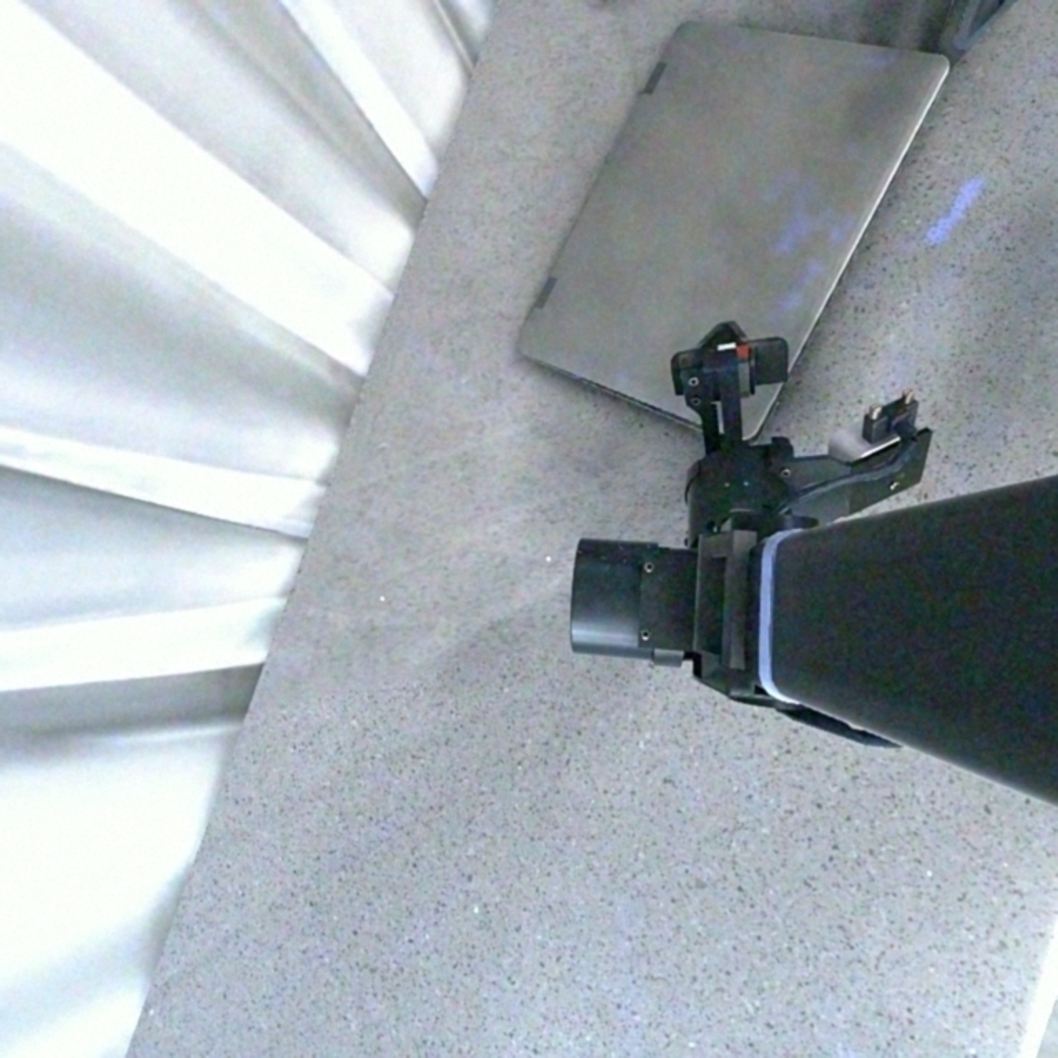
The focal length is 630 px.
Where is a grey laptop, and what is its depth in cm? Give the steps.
Pixel: (788, 123)
Endpoints: (634, 403), (818, 38)
Apparent size = sqrt((818 - 634)^2 + (403 - 38)^2) = 409 px
Actual size ≈ 30.7 cm
Depth = focal length * actual size / apparent size = 630 * 30.7 / 409 = 47.3 cm
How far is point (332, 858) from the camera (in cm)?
54.9
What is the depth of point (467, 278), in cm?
57.5
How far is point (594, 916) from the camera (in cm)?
47.5
